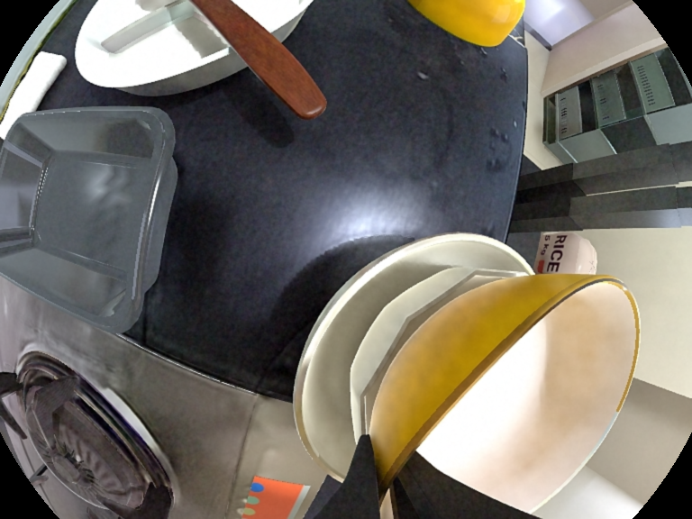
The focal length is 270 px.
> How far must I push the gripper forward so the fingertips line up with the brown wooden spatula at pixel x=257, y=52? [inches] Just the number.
1.2
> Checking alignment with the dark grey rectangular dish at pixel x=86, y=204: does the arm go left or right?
left
